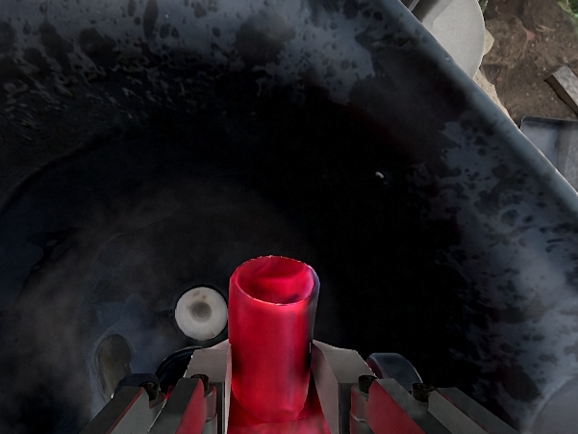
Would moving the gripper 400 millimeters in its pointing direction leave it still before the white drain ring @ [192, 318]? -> no
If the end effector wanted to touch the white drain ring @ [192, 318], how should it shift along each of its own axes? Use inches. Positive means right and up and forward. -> -2.9, -2.2, 9.8
